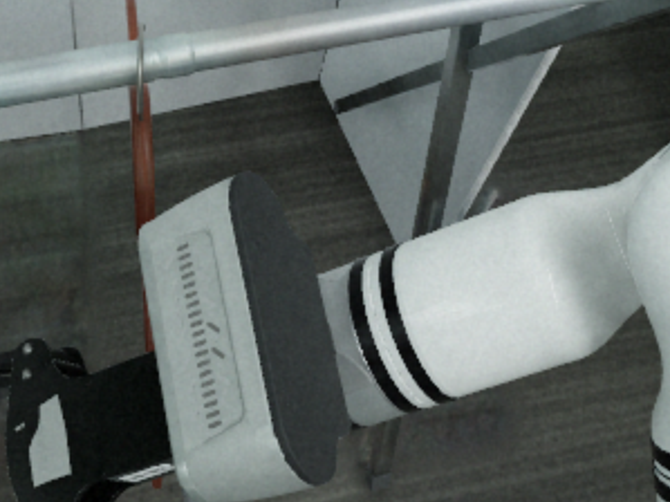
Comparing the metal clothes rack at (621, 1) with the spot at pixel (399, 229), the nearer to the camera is the metal clothes rack at (621, 1).
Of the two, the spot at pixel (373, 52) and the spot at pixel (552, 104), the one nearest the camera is the spot at pixel (373, 52).
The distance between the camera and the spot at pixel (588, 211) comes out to 1.4 ft.
